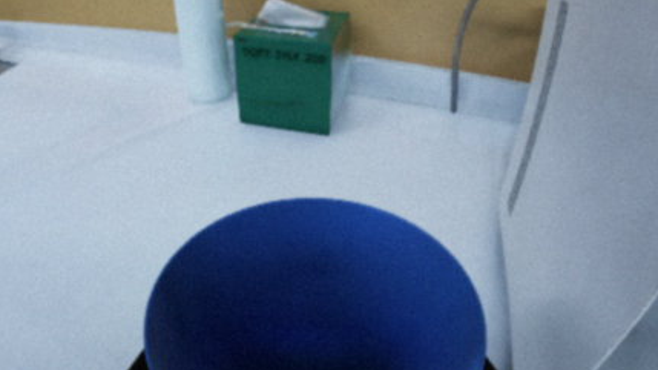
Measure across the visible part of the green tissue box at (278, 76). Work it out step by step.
True size: about 14.4 cm
Edge pixels: (236, 81), (349, 70)
Size in pixels = sqrt((349 - 236)^2 + (81 - 70)^2) = 114 px
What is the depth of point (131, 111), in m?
0.563
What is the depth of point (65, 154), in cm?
47.2
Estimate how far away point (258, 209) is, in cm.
13.4
